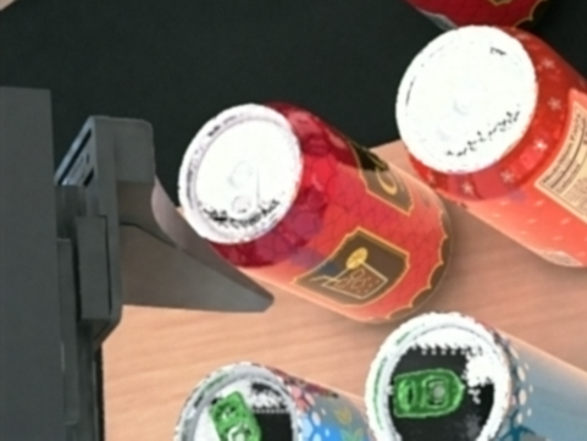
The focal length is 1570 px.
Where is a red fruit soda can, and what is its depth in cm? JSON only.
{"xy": [549, 167], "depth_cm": 54.8}
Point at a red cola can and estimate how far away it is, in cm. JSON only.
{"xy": [353, 205], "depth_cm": 59.6}
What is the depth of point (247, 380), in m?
0.547
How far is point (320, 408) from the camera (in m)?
0.542
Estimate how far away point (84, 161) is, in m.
0.446
